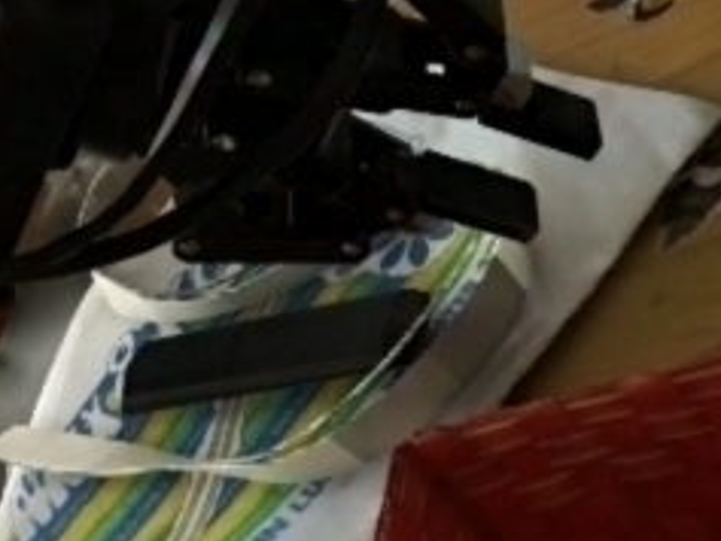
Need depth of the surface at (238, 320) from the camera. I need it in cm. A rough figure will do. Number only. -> 73
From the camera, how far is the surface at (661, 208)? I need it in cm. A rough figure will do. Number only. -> 62
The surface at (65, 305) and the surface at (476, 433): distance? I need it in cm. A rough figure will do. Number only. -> 122
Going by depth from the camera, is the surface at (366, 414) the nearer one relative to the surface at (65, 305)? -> yes
